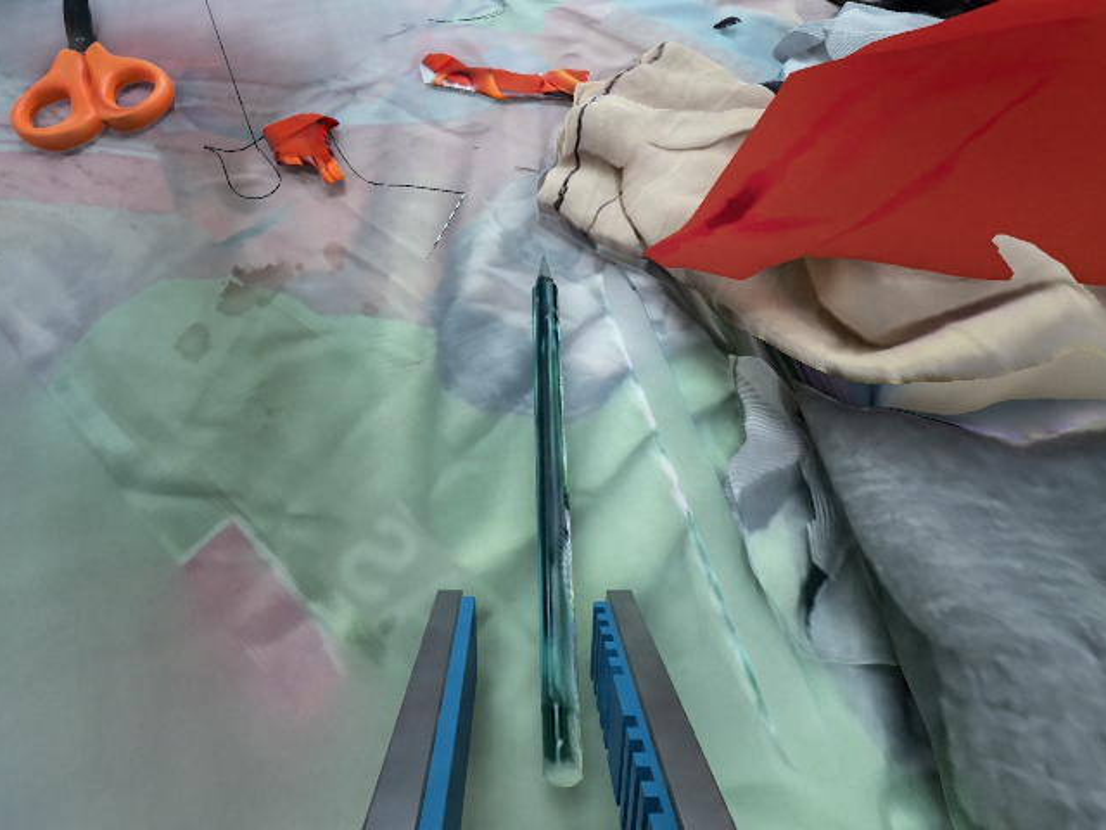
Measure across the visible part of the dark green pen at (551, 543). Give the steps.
True size ~ 13.1 cm
Opposite edges: (537, 280), (564, 786)
Size in pixels = sqrt((564 - 537)**2 + (786 - 280)**2) = 507 px
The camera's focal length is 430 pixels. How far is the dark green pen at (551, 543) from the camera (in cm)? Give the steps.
Depth = focal length * true size / size in pixels = 430 * 13.1 / 507 = 11.1 cm
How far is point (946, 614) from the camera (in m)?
0.082
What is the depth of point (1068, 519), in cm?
9.9
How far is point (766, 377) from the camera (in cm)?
12.3
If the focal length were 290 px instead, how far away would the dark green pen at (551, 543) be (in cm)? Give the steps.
Depth = focal length * true size / size in pixels = 290 * 13.1 / 507 = 7.5 cm
